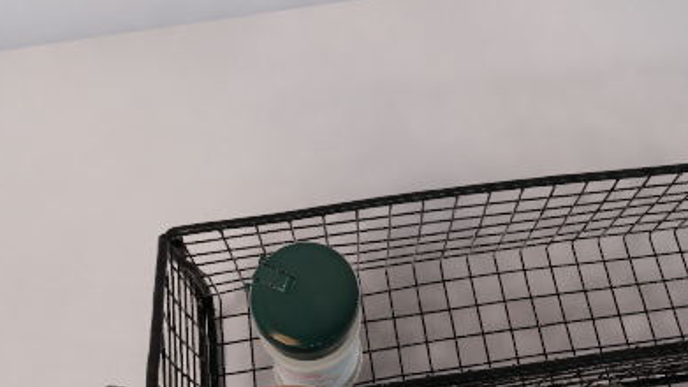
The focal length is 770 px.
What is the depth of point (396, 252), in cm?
40.7
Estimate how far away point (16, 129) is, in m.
0.44
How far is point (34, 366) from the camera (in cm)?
37.5
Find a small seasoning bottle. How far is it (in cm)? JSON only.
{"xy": [315, 331], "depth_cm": 24.3}
